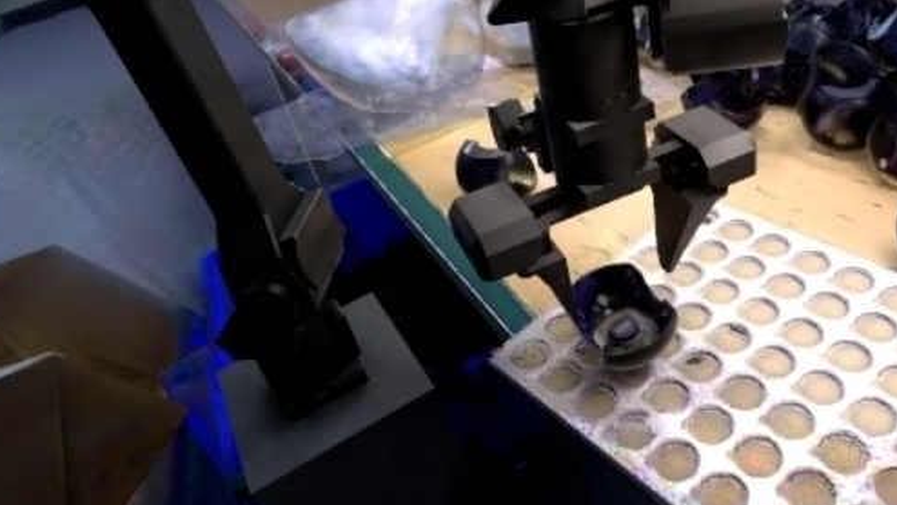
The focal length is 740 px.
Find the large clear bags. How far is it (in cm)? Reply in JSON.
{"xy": [380, 39], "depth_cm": 93.2}
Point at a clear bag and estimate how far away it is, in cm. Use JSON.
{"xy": [356, 118], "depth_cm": 90.3}
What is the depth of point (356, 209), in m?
1.22
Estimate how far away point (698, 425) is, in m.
0.46
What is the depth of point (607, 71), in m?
0.38
